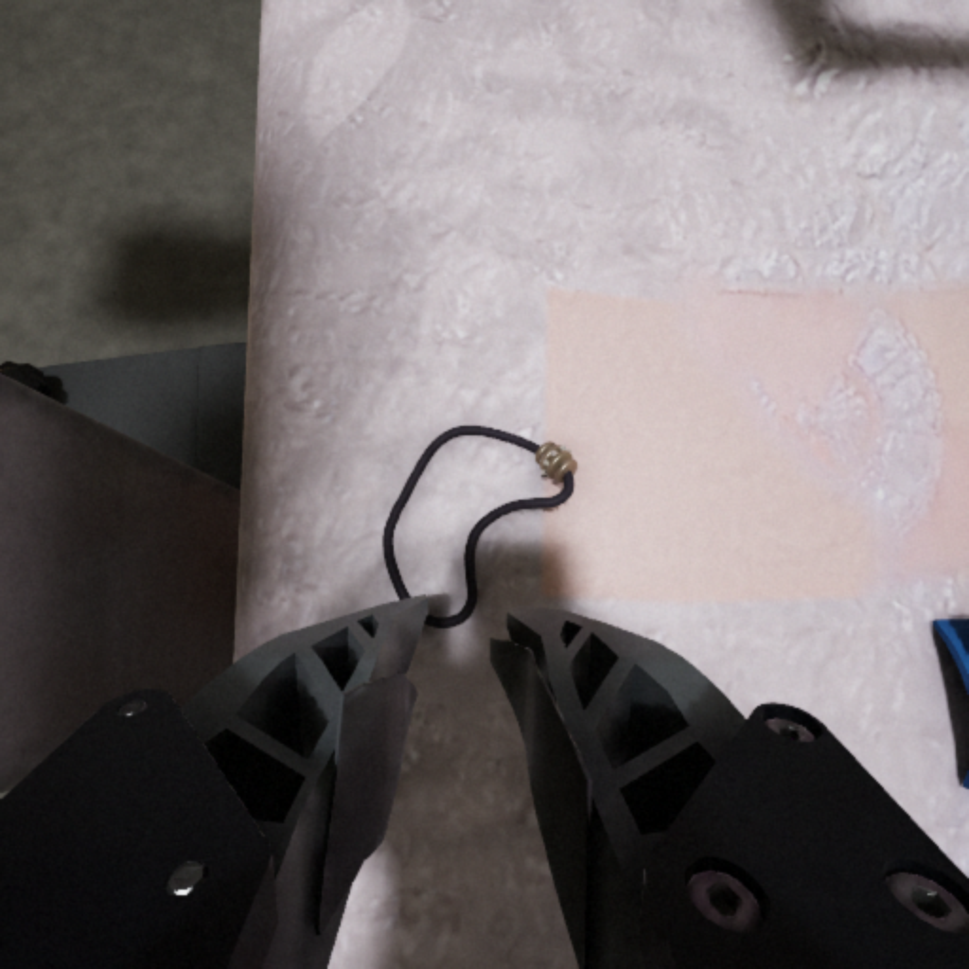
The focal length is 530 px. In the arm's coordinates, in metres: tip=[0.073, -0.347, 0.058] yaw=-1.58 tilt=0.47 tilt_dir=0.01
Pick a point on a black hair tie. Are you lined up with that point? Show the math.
Black hair tie: at (551, 466)
Going straight down, the gripper lands at: (468, 627)
Error right in the picture ≈ 0.024 m
Error up in the picture ≈ 0.048 m
Picture right, in the arm's axes = (cos(yaw), sin(yaw)) = (cos(-1.58), sin(-1.58)) = (-0.009, -1.000)
Picture up, in the arm's axes = (-sin(yaw), cos(yaw)) = (1.000, -0.009)
Move = error right × picture right + error up × picture up = 0.024 × (-0.009, -1.000) + 0.048 × (1.000, -0.009) = (0.048, -0.024) m
Goal = tip + move = (0.073, -0.347) + (0.048, -0.024) = (0.121, -0.371) m
Length of the move = √(0.048² + (-0.024)²) = 0.054 m
Lined up (within 0.02 m)? 0.054 ≥ 0.02, so no
